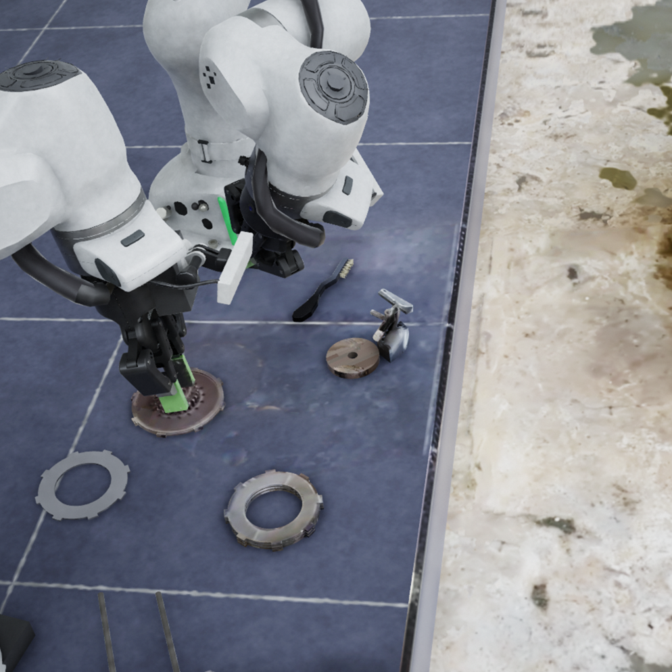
3D distance between the clutch plate at (x=260, y=482) and the single grey clutch ring at (x=63, y=510) ... 22 centimetres.
3D distance between the black handled wire brush at (x=303, y=309) and the spot at (x=464, y=391) ... 28 centimetres.
3D distance between the small brown metal disc at (x=366, y=347) and the spot at (x=235, y=402) ... 17 centimetres.
3D distance between the spot at (x=493, y=159) and the spot at (x=213, y=326) ... 76 centimetres.
3D distance between the spot at (x=187, y=251) and the spot at (x=636, y=165) ... 115 centimetres.
